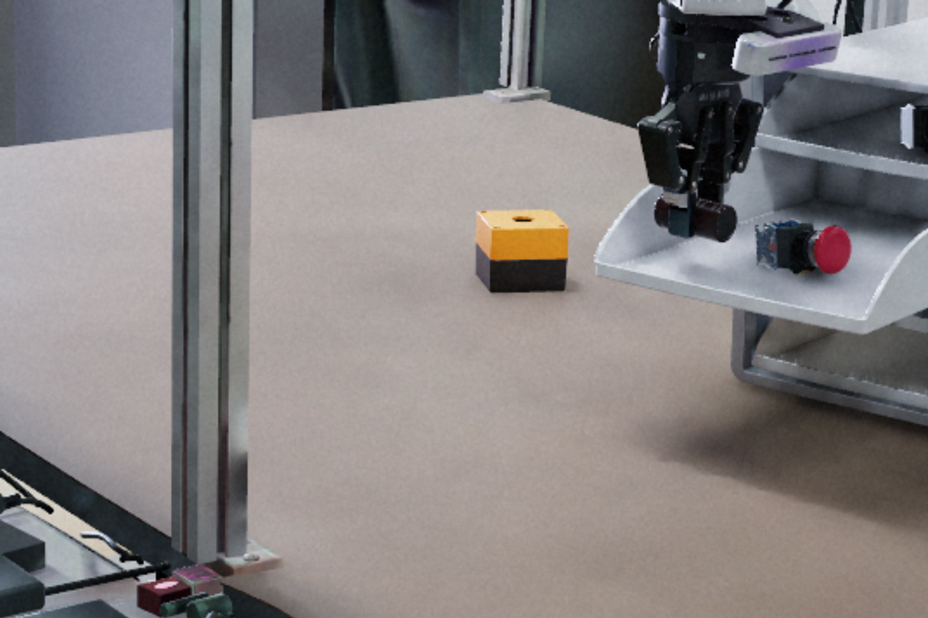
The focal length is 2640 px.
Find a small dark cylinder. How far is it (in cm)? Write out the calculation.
Pixel: (722, 229)
Edge pixels: (694, 216), (735, 226)
Span in pixels = sqrt((735 - 694)^2 + (226 - 216)^2) = 42 px
Actual span ≈ 3.5 cm
Depth = focal length * actual span / span in pixels = 2640 * 3.5 / 42 = 220.0 cm
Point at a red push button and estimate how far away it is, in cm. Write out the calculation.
Pixel: (790, 251)
Edge pixels: (801, 273), (804, 223)
Span in pixels = sqrt((804 - 801)^2 + (273 - 223)^2) = 50 px
Actual span ≈ 4.0 cm
Depth = focal length * actual span / span in pixels = 2640 * 4.0 / 50 = 211.2 cm
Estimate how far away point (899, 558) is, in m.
1.947
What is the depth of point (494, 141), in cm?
320.5
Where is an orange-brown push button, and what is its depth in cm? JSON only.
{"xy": [927, 122], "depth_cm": 222.6}
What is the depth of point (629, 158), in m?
3.150
